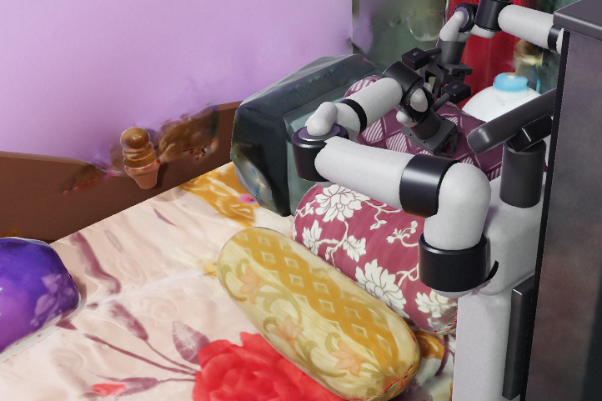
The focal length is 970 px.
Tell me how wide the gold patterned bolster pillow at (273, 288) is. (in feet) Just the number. 0.7
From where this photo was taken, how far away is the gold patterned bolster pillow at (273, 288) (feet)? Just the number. 6.1
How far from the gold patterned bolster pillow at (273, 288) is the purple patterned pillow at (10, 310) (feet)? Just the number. 1.7
